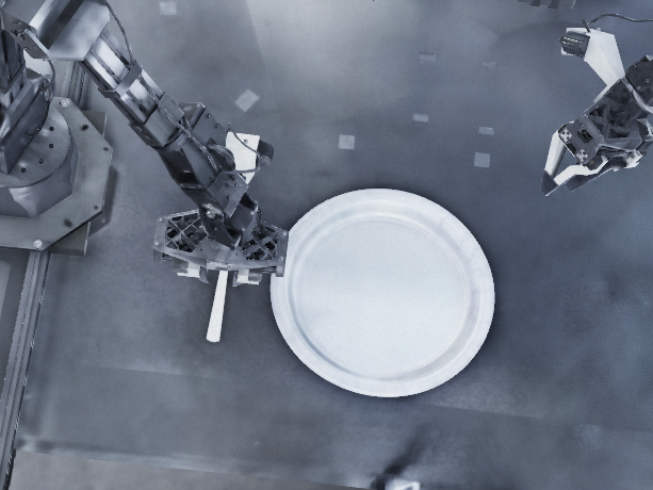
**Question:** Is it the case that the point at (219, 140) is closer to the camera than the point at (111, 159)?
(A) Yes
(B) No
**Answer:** (A) Yes

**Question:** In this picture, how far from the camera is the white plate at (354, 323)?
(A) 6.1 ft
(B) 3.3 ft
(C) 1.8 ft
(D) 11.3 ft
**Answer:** (A) 6.1 ft

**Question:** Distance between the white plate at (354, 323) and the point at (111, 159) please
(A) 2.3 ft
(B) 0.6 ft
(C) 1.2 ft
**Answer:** (C) 1.2 ft

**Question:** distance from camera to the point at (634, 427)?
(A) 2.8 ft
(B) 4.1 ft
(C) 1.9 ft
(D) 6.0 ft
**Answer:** (D) 6.0 ft

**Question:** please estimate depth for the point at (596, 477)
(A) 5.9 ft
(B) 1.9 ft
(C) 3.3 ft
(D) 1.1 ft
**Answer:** (A) 5.9 ft

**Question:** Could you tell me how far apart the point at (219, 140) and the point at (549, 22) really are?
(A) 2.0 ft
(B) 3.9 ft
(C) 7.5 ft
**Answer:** (A) 2.0 ft

